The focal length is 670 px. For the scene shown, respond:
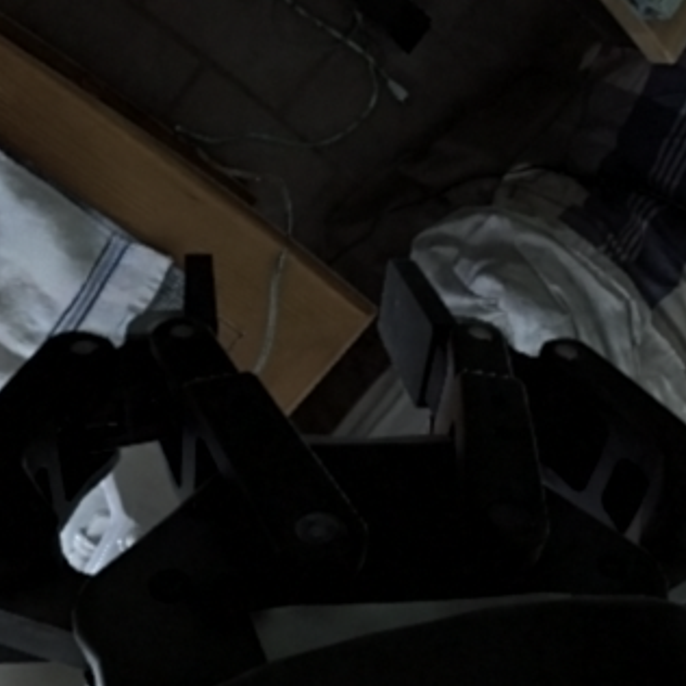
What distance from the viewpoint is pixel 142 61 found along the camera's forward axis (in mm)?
1000

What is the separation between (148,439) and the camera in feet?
0.407

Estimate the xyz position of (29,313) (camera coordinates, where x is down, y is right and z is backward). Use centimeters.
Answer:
(-2.4, -25.1, -49.9)

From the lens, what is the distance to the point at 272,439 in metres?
0.092

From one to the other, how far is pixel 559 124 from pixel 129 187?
0.612 meters

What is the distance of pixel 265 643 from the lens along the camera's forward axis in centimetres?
6.8

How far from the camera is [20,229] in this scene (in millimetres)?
462

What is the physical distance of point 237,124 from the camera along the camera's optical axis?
1.084m

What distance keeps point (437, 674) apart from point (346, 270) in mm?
1108

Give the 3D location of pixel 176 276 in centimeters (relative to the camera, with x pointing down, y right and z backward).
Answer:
(-5.3, -13.2, -52.4)

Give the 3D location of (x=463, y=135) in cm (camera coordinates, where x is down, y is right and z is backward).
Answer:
(-33.8, 21.1, -108.2)

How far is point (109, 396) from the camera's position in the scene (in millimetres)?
115

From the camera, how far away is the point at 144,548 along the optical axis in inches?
3.10

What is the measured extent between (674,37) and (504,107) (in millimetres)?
595

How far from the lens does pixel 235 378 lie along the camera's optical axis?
10.3 cm

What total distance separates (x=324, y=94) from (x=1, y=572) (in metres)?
1.127

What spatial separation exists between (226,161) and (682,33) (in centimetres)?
80.3
